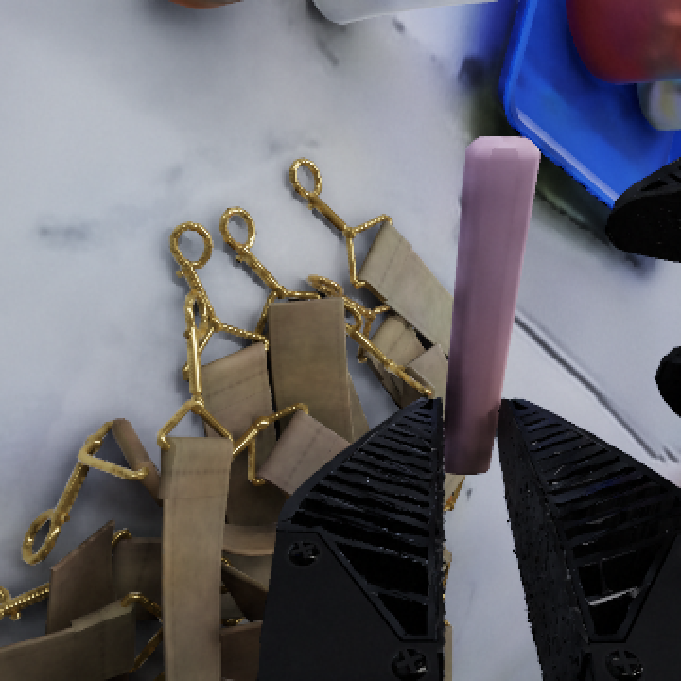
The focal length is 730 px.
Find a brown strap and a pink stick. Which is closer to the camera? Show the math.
Brown strap: pixel (193, 470), depth ≈ 26.6 cm
Pink stick: pixel (494, 267), depth ≈ 13.0 cm
Comparison: 13.0 < 26.6
Closer to the camera: pink stick
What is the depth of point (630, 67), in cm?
46.4
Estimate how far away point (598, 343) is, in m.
0.57
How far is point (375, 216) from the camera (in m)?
0.37
